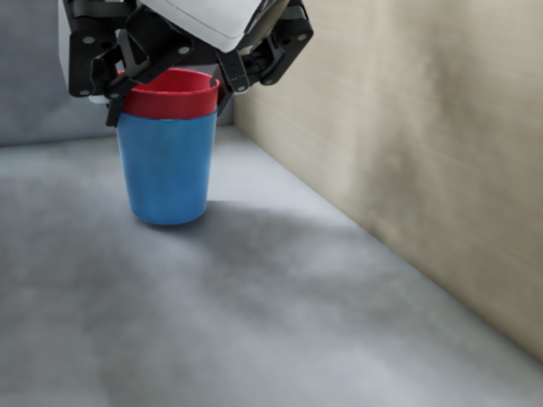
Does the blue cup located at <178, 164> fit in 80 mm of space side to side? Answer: Yes
